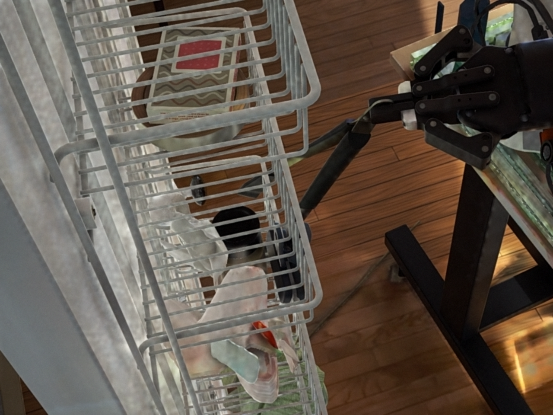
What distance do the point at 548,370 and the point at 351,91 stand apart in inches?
41.33

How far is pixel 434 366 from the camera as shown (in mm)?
2118

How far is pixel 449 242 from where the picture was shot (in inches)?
91.43

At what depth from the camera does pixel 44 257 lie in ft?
1.044

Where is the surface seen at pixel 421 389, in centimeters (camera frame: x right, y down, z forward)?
(35.7, 44.9, 208.6)

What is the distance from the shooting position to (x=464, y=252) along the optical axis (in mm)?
1757

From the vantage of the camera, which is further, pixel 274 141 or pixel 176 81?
pixel 176 81

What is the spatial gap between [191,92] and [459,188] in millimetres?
2046

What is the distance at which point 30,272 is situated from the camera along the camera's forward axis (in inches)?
12.52

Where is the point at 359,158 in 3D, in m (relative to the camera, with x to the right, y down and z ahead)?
(0.247, -0.147, 2.510)

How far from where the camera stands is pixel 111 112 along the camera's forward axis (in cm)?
72.2

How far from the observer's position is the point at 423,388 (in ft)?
6.850

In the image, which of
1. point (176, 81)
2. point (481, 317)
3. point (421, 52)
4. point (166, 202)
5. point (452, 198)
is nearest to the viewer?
point (176, 81)

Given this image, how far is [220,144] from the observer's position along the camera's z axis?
1.425ft

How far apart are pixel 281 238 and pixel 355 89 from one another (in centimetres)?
198.6

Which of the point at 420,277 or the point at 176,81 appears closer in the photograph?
the point at 176,81

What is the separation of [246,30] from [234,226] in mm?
287

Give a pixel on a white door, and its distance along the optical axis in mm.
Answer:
(96, 322), 407 mm
